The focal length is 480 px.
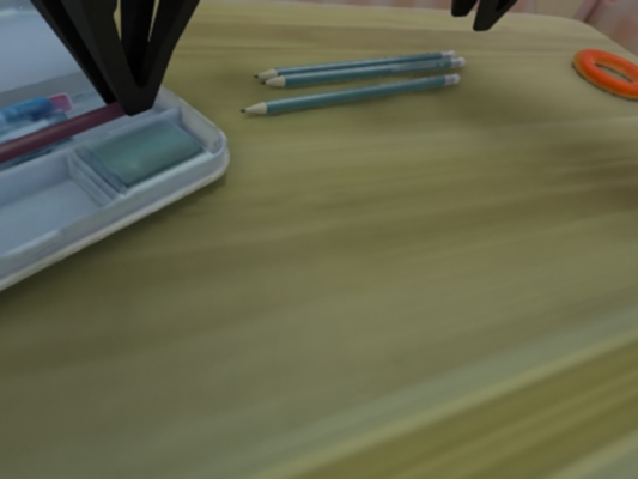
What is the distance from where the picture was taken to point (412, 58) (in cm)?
37.0

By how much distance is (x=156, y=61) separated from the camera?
219mm

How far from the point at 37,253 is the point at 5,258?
1.2 cm

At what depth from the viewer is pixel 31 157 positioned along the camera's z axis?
212 millimetres

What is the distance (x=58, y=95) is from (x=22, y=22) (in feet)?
0.283

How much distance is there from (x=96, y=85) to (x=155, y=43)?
0.109 ft

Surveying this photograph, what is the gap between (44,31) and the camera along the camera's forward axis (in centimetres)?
27.1

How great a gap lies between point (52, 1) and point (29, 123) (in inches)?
2.21

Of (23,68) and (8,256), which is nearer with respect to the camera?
(8,256)

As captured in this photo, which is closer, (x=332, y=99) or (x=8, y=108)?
(x=8, y=108)

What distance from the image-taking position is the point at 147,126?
8.78 inches

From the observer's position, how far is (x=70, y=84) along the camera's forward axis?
23.2 cm

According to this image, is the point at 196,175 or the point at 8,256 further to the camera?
the point at 196,175

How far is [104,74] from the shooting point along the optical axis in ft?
0.675

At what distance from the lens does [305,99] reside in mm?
293

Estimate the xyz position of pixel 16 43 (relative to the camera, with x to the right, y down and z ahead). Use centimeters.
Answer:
(-16.7, -10.8, 25.6)

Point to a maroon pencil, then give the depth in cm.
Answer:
(40, 137), 20.0 cm

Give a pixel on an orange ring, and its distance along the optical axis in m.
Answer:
(600, 78), 0.431 m

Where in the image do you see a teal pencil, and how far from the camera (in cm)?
(320, 76), 31.8 cm

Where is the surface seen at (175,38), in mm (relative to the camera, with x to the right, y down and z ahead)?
(-66, -93, 217)

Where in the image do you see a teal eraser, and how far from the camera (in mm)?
[137, 164], 204 mm
